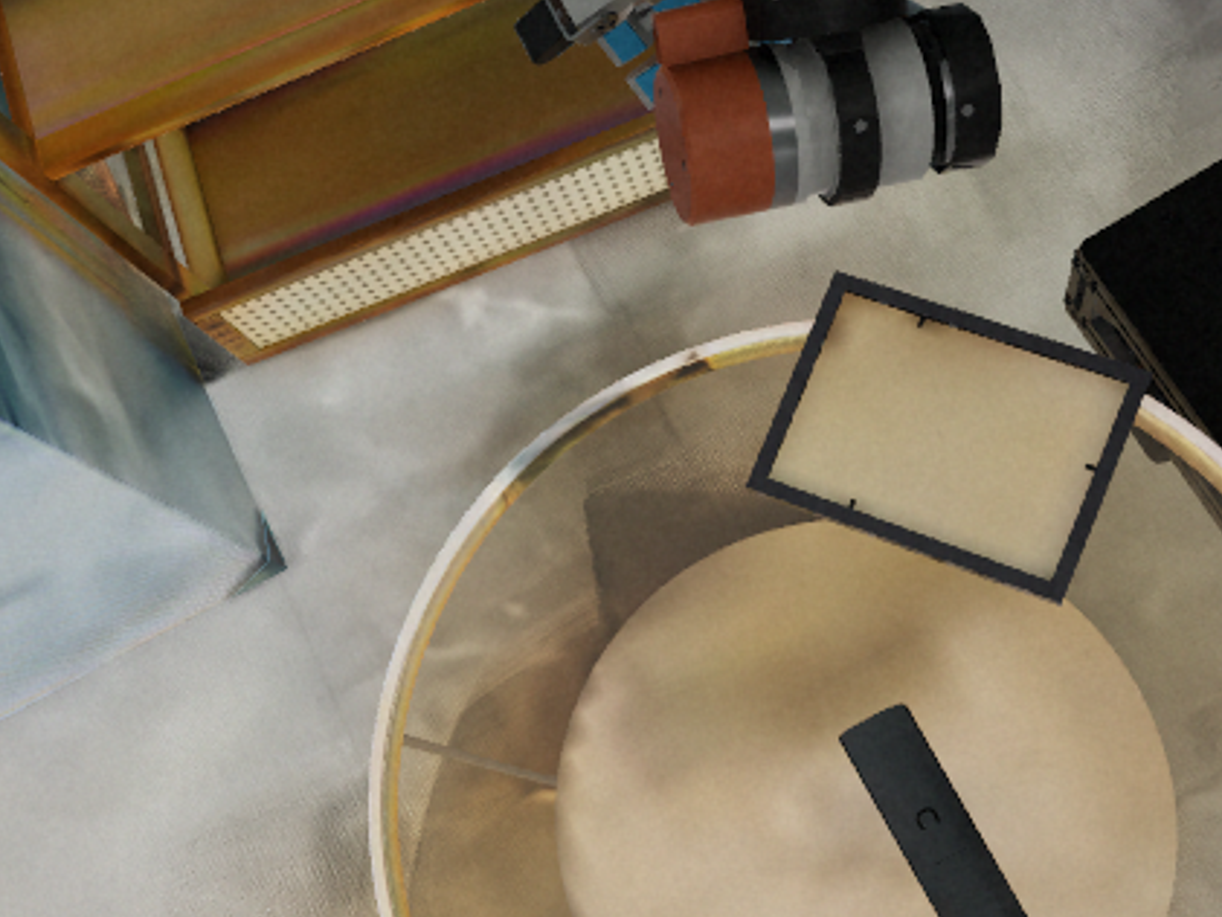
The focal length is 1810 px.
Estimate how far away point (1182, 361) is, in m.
1.20
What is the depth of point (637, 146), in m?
1.52
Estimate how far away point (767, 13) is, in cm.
73.0
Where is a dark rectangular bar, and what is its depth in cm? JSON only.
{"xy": [895, 750], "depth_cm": 109.3}
